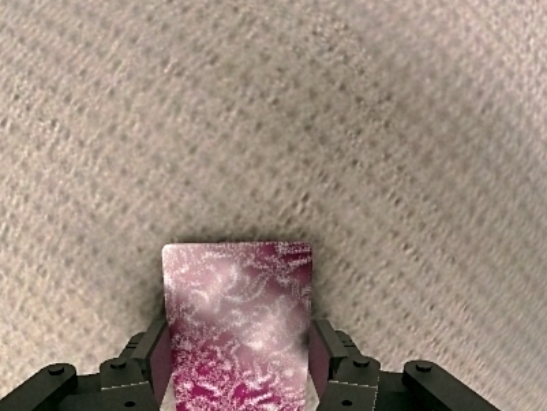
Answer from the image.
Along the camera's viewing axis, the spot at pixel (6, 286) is 13.8 centimetres out.
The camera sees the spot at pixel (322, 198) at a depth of 15.2 centimetres.
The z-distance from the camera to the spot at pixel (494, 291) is 16.4 centimetres.
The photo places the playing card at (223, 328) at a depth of 13.9 centimetres.
